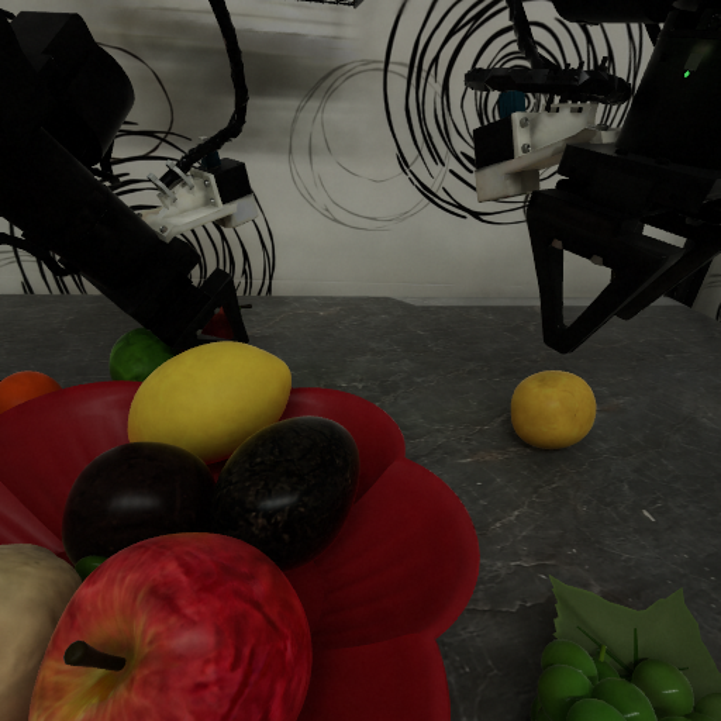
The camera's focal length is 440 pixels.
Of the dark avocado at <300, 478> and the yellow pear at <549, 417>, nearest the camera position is the dark avocado.
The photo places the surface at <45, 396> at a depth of 24.5 cm.
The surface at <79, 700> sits 10.9 cm from the camera.
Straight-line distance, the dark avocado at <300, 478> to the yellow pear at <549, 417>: 18.3 cm.
